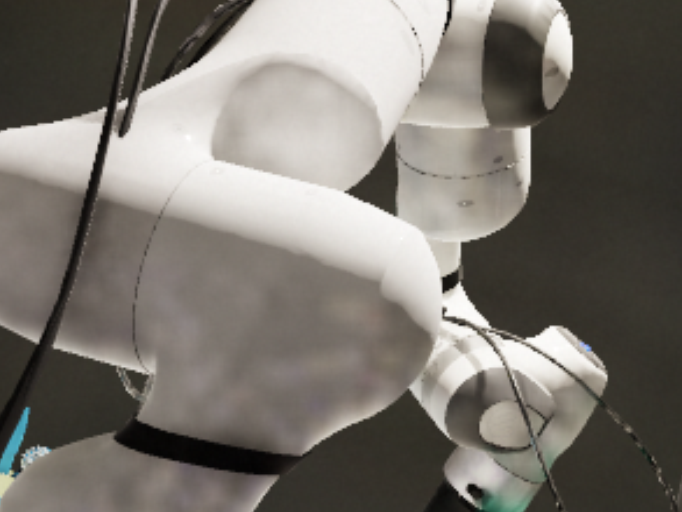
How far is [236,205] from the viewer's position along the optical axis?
1.979ft

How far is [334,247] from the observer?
588mm

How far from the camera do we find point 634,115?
2152 millimetres

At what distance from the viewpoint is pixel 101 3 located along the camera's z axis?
225.8 cm

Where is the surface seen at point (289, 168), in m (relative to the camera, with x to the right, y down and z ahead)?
(-0.027, -0.048, 0.709)

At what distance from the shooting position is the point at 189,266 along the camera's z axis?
23.38 inches

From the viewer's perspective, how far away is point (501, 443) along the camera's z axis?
1.157m

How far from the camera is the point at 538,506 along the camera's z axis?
2140 millimetres

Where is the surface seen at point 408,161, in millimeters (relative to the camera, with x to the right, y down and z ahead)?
(53, -75, 1017)

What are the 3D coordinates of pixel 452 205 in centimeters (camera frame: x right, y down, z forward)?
(8.8, -3.9, 101.3)

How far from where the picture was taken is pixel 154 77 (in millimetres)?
2242

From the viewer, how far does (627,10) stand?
2.162m
